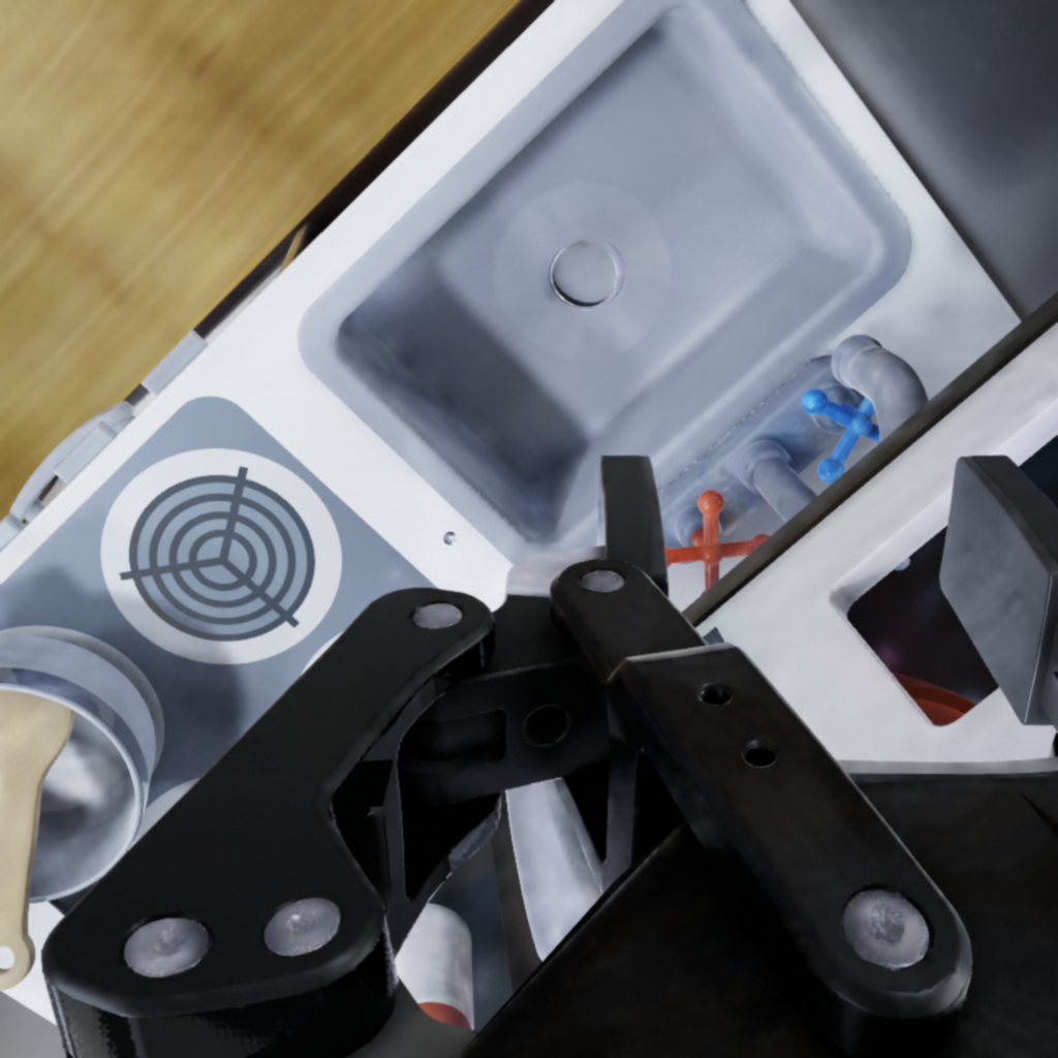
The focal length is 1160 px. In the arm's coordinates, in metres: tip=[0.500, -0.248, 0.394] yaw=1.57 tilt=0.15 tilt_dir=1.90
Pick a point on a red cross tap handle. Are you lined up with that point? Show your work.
Red cross tap handle: at (707, 541)
Going straight down, the gripper lands at: (496, 189)
Error right in the picture ≈ 0.084 m
Error up in the picture ≈ -0.149 m
Picture right, in the arm's axes = (cos(yaw), sin(yaw)) = (cos(1.57), sin(1.57)) = (0.001, 1.000)
Picture up, in the arm's axes = (-sin(yaw), cos(yaw)) = (-1.000, 0.001)
Move = error right · picture right + error up · picture up = 0.084 · (0.001, 1.000) + (-0.149) · (-1.000, 0.001) = (0.149, 0.084) m
Target = tip + move = (0.500, -0.248) + (0.149, 0.084) = (0.649, -0.164) m
Distance to move = √(0.149² + 0.084²) = 0.171 m
Lined up (within 0.02 m)? 0.171 ≥ 0.02, so no
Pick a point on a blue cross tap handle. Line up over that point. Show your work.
Blue cross tap handle: at (852, 421)
Going straight down, the gripper lands at: (496, 189)
Error right in the picture ≈ 0.149 m
Error up in the picture ≈ -0.092 m
Picture right, in the arm's axes = (cos(yaw), sin(yaw)) = (cos(1.57), sin(1.57)) = (0.001, 1.000)
Picture up, in the arm's axes = (-sin(yaw), cos(yaw)) = (-1.000, 0.001)
Move = error right · picture right + error up · picture up = 0.149 · (0.001, 1.000) + (-0.092) · (-1.000, 0.001) = (0.092, 0.149) m
Target = tip + move = (0.500, -0.248) + (0.092, 0.149) = (0.592, -0.099) m
Distance to move = √(0.092² + 0.149²) = 0.175 m
Lined up already (within 0.02 m)? 0.175 ≥ 0.02, so no
